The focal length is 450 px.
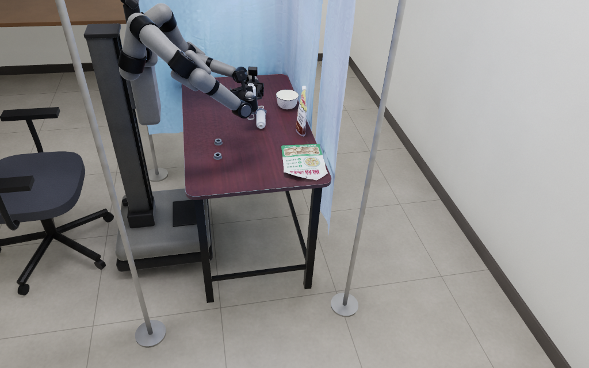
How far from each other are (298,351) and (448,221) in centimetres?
131.7

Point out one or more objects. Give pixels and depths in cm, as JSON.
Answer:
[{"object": "white bowl", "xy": [289, 103], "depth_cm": 230.1}]

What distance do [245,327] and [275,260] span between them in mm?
450

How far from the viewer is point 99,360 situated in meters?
2.020

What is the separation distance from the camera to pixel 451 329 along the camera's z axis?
7.307ft

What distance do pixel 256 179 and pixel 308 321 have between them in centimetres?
80.4

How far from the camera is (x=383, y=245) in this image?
2.644 m

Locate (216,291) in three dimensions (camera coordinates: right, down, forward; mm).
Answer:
(-402, 556, 2338)

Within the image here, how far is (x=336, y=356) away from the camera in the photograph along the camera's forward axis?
2088mm

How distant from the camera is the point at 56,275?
237.3 cm

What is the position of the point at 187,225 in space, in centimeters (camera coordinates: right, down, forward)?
(-56.8, 22.2, 241.3)

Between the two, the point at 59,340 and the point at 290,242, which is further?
the point at 290,242

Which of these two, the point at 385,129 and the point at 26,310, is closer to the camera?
the point at 26,310

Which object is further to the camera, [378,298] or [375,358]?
[378,298]

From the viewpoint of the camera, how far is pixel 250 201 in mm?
2891

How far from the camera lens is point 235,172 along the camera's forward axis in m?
1.917

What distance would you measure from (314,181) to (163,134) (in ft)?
6.290

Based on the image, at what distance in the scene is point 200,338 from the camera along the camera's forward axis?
6.983 feet
